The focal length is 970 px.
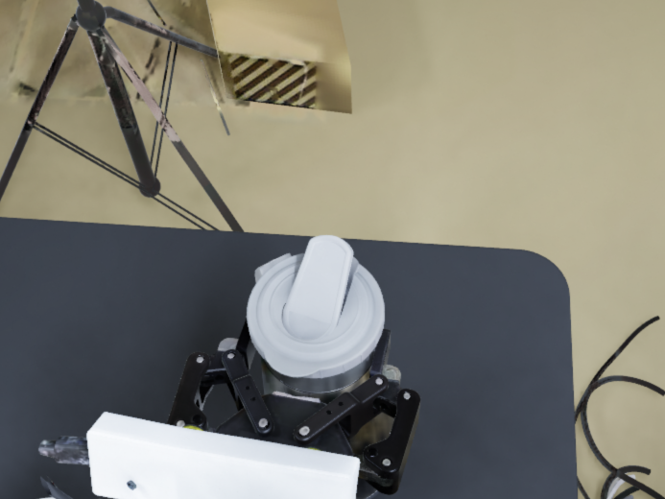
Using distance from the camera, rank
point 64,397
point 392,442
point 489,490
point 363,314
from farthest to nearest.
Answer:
point 64,397 > point 489,490 > point 363,314 > point 392,442

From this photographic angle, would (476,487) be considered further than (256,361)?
No

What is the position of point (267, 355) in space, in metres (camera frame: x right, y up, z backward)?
(-0.040, -0.065, -0.590)

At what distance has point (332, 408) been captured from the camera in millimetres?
574

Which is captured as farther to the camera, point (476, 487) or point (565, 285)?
point (565, 285)

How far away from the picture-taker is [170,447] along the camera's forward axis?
46.3cm

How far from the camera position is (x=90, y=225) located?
0.964 m

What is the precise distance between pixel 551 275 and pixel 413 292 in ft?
0.433

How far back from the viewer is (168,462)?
46.5 cm

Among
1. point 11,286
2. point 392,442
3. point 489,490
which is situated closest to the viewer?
point 392,442

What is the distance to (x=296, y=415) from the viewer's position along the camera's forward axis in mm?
579

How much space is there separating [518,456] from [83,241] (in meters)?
0.463

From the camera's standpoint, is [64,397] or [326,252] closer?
[326,252]

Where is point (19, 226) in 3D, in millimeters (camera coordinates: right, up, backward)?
(-313, 22, -966)

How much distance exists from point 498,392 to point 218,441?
1.430 feet

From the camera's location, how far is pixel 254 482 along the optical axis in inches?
18.13

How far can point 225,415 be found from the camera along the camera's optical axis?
852 mm

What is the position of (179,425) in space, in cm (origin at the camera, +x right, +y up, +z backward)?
(-9.0, -10.4, -57.3)

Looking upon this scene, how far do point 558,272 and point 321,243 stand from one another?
0.384m

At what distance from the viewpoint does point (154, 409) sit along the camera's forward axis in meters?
0.858

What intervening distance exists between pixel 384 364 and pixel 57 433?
1.234ft

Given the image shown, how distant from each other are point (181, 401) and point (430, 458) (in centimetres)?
31.0

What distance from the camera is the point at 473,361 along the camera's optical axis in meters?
0.872
